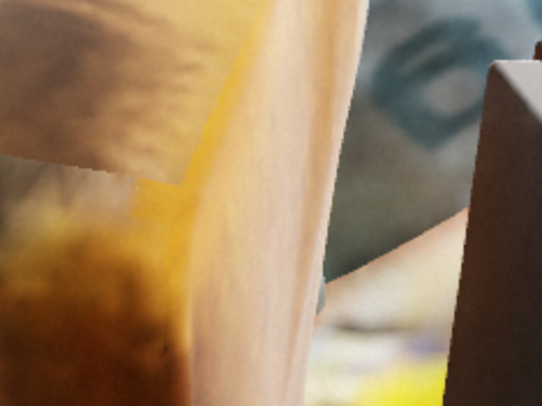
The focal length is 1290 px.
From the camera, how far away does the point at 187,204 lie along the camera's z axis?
7.5 centimetres

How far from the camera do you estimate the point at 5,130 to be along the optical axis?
0.251 ft

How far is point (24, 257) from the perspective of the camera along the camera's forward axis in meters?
0.073

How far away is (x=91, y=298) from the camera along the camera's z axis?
73 mm

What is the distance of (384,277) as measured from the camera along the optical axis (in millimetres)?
205

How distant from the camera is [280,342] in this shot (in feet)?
0.390
